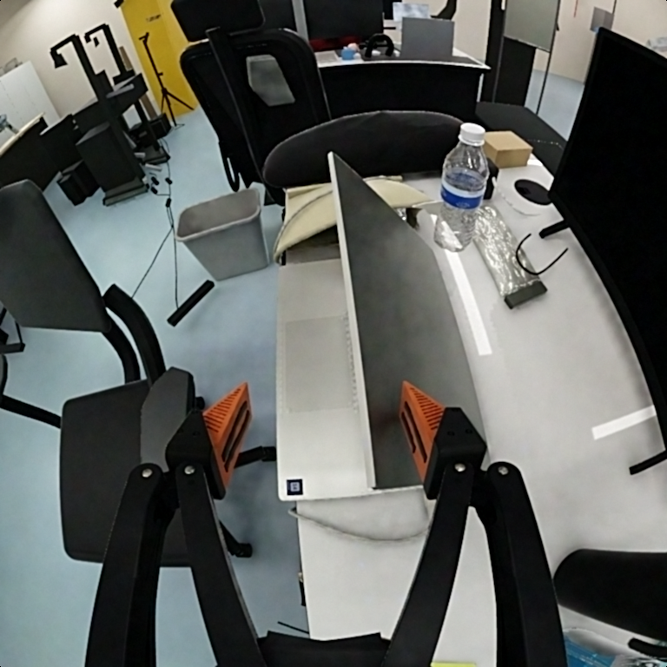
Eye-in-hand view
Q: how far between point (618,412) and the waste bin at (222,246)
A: That's roughly 141 centimeters.
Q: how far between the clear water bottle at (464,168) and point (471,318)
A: That's roughly 20 centimeters.
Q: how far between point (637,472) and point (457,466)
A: That's roughly 39 centimeters.
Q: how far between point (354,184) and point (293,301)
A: That's roughly 18 centimeters.
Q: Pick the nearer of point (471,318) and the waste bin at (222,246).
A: Looks like point (471,318).
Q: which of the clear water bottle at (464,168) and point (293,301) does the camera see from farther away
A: Farther: point (293,301)
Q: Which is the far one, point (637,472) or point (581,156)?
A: It would be point (581,156).
